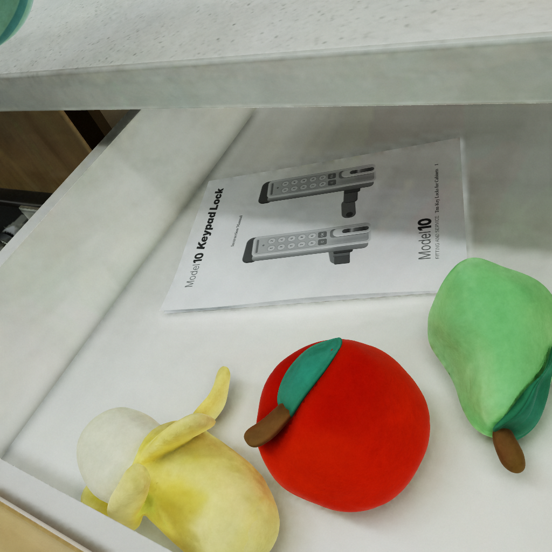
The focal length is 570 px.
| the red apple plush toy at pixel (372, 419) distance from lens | 23 centimeters |
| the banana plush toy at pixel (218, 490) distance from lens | 26 centimeters |
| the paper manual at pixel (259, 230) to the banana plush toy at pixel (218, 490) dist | 22 centimeters |
